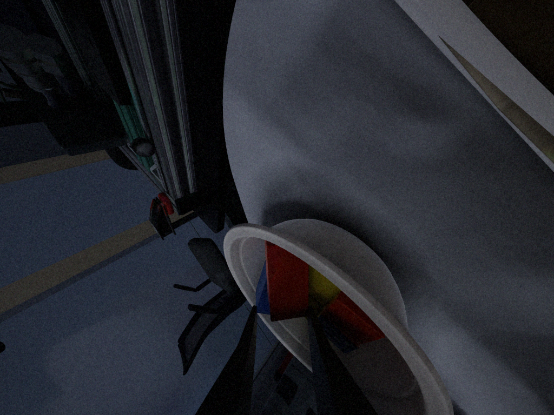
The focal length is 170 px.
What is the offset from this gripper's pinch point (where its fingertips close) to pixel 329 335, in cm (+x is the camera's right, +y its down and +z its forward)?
(3.7, 2.5, 0.9)

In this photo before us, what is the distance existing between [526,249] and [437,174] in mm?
45

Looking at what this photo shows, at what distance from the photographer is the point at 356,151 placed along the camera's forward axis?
9.4 centimetres

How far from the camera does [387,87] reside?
74 millimetres

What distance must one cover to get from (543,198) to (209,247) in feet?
4.335

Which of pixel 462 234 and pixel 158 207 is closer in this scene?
pixel 462 234

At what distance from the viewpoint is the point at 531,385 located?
0.304 feet

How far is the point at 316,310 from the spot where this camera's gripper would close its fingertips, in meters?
0.039

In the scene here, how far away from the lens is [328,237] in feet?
0.323

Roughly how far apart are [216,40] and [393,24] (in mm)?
113

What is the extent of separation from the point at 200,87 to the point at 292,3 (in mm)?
105

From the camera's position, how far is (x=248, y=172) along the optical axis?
0.170 metres

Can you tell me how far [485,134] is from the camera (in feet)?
0.206

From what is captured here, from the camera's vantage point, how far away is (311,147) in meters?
0.111

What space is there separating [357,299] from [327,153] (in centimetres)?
8.1

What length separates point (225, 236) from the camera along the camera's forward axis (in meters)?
0.126

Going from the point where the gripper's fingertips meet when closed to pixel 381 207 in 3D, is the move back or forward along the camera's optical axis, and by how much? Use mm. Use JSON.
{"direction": "back", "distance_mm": 23}

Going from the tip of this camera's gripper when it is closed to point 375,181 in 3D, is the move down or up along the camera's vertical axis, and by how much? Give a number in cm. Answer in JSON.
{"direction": "up", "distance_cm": 9.1}

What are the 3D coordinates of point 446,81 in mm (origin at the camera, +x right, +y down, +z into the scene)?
(63, -47, 63)

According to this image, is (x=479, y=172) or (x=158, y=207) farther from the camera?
(x=158, y=207)

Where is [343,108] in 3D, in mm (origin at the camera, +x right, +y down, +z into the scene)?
(35, -52, 89)

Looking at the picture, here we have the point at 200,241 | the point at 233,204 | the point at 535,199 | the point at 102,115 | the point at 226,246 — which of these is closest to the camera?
the point at 535,199

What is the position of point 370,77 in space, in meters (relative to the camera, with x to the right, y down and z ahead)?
(0.042, -0.059, 0.076)

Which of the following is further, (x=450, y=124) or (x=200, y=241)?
(x=200, y=241)

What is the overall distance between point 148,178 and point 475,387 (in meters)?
0.451

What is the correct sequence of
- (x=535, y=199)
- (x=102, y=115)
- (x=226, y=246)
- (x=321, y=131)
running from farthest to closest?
1. (x=102, y=115)
2. (x=226, y=246)
3. (x=321, y=131)
4. (x=535, y=199)

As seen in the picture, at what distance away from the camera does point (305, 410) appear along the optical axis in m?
0.150
